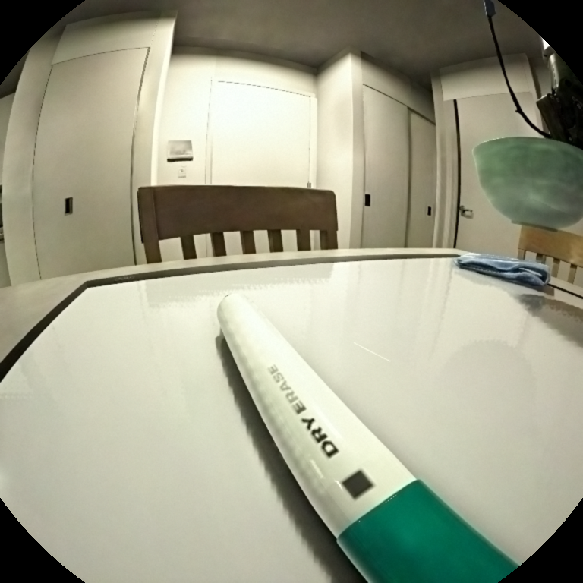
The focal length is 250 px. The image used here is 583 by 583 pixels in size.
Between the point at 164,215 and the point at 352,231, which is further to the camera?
the point at 352,231

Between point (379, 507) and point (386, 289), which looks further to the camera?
point (386, 289)

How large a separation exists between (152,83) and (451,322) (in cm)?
187.0

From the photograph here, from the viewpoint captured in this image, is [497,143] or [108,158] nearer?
[497,143]

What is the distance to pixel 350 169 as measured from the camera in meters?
1.805

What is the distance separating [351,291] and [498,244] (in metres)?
2.105

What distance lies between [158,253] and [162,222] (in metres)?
0.057

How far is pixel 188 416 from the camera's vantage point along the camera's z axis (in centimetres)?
6.3

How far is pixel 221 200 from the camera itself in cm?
43.2

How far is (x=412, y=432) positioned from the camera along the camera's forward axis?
0.057 meters

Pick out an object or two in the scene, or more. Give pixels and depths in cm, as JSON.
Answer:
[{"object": "mint green bowl", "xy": [526, 196], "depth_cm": 12.8}, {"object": "chair", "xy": [273, 212], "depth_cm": 49.0}, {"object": "blue cloth", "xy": [484, 263], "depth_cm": 25.3}, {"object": "marker", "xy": [341, 470], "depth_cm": 3.2}]

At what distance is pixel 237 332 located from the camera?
0.082 metres

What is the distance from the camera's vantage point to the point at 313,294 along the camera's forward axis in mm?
169

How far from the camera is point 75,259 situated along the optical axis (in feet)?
3.691

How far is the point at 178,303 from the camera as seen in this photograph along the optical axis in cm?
14.6

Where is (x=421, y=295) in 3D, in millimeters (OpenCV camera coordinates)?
(99, 3, 169)

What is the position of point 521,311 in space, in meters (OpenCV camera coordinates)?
(0.185, 0.016, 0.135)

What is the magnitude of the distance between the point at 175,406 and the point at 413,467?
70 millimetres
